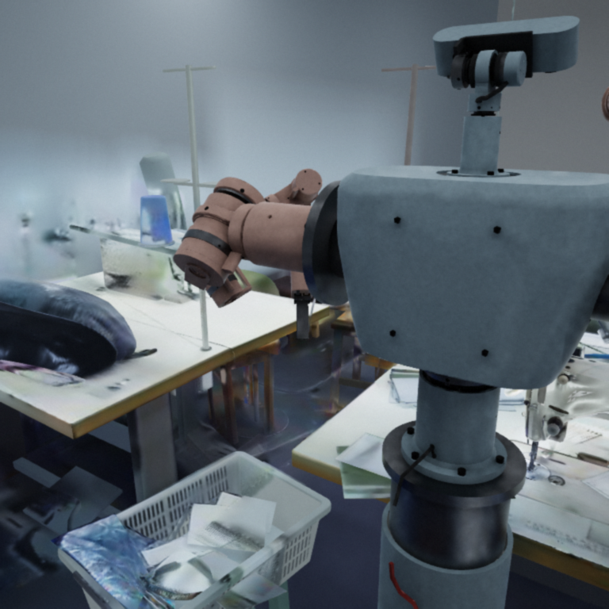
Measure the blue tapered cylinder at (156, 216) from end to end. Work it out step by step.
Actual span ≈ 13.9 cm
Edges: (156, 195), (156, 245)
Span in the image = 245 − 195 = 50 px
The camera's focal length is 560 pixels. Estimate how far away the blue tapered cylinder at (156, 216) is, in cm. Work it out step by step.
Depth = focal length × actual span ÷ span in the image = 560 × 13.9 ÷ 50 = 155.7 cm
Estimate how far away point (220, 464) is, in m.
1.452
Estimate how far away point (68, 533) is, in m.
1.185
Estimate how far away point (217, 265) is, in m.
0.809
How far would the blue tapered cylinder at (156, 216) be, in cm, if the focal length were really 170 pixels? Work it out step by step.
Depth = focal length × actual span ÷ span in the image = 170 × 13.9 ÷ 50 = 47.3 cm
